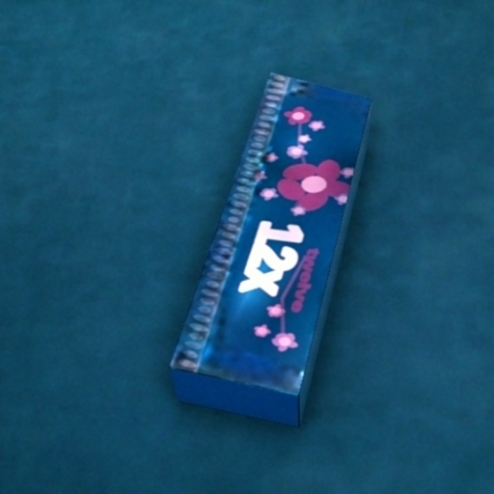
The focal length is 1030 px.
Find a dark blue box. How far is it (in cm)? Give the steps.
Position in the image: (284, 295)
Endpoints: (214, 234), (338, 264)
Size in pixels = √((338 - 214)² + (264 - 234)²) = 128 px
Physical size ≈ 5.7 cm
Depth = focal length × physical size / size in pixels = 1030 × 5.7 / 128 = 45.9 cm
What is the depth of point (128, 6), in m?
0.576
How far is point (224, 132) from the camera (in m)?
0.525
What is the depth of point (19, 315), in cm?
47.4
